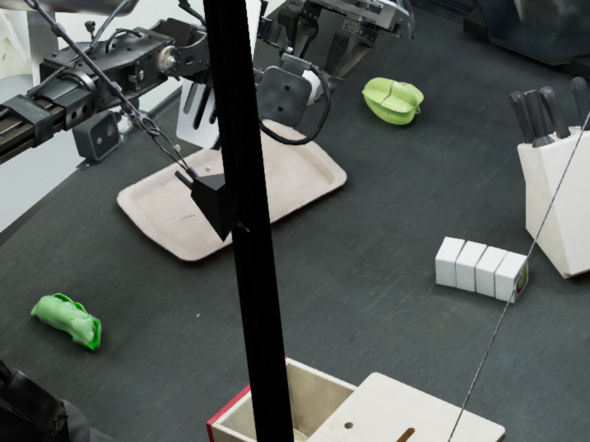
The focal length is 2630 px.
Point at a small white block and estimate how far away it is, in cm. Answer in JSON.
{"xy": [445, 255], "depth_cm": 270.0}
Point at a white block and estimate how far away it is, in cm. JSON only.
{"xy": [494, 254], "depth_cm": 269.9}
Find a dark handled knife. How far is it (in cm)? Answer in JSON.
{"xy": [582, 102], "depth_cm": 269.0}
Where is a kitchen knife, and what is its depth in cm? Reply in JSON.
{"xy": [560, 127], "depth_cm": 268.3}
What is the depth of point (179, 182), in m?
2.867
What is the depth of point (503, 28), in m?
3.007
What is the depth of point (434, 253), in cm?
276.1
